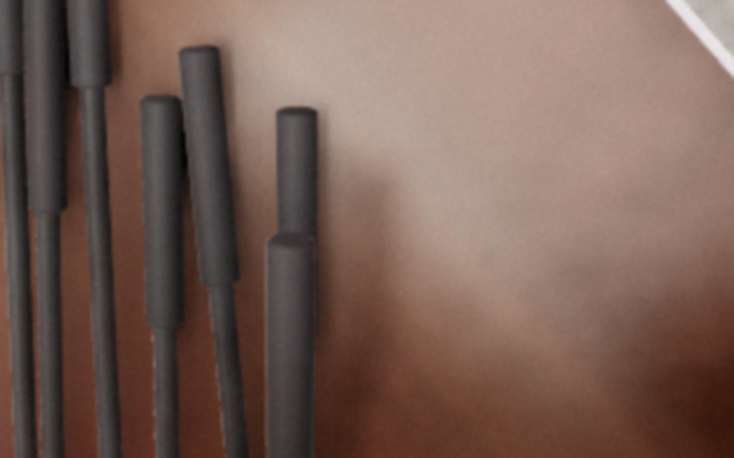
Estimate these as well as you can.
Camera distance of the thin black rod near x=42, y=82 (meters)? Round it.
0.12 m.

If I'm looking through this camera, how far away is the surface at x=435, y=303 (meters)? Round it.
0.12 m.

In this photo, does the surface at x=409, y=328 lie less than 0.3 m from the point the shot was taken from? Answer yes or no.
Yes.

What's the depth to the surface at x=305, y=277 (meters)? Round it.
0.10 m.

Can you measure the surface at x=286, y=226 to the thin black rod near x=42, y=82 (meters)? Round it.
0.03 m.

